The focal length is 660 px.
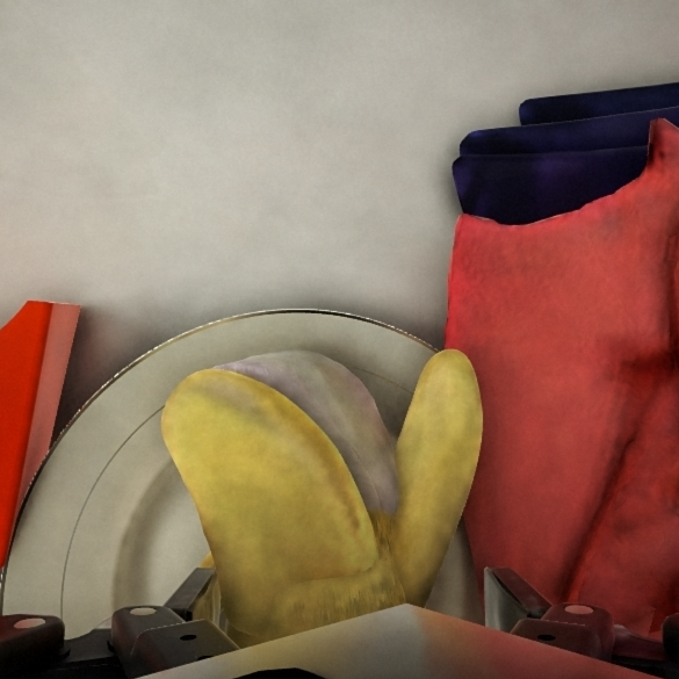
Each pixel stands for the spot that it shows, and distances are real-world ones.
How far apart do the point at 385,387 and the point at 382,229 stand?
5.4 cm

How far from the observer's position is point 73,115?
199 mm

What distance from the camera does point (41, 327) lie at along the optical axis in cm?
15.9

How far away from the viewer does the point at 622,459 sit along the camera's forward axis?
189 mm

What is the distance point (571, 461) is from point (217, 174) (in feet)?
0.448

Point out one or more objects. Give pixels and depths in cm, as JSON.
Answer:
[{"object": "yellow plush banana", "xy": [302, 533], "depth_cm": 14.4}]

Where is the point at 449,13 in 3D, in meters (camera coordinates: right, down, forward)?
(0.038, -0.112, 0.225)

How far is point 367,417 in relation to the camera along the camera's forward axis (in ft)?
0.545

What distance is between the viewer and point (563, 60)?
0.232 metres

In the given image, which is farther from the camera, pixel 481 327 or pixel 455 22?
pixel 455 22

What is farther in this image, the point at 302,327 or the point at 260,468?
the point at 302,327

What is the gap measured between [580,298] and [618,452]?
4.5cm

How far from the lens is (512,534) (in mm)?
186

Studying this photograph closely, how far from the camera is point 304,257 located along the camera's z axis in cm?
20.9

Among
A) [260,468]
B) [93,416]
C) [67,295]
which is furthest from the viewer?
[67,295]

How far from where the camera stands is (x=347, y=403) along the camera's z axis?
164 mm

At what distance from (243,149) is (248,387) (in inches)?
3.72

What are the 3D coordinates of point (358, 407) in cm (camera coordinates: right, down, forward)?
(0.5, 1.7, 16.6)
